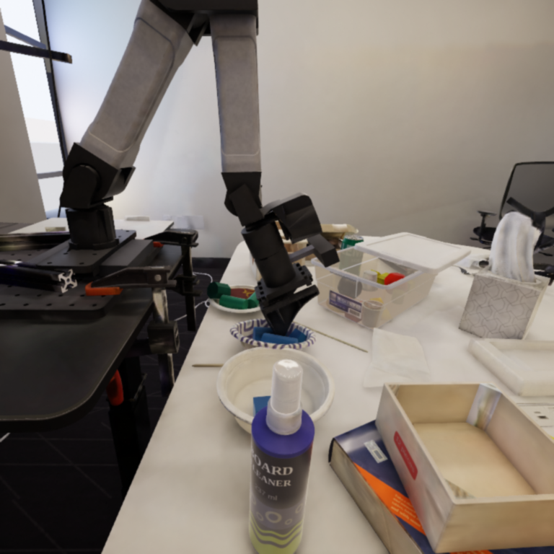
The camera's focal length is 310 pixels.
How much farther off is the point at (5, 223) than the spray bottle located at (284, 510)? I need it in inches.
Close to 19.3 in.

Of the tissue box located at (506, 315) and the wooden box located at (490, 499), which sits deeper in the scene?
The tissue box.

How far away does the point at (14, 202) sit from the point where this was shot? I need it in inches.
The camera is 57.7 in from the point at (14, 202).

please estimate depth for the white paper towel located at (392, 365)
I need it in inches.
I'd say 21.0 in.

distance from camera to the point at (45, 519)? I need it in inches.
38.0 in from the camera.

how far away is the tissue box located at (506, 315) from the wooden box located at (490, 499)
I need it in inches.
Around 19.2 in.

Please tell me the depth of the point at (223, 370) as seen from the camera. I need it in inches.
16.7 in.

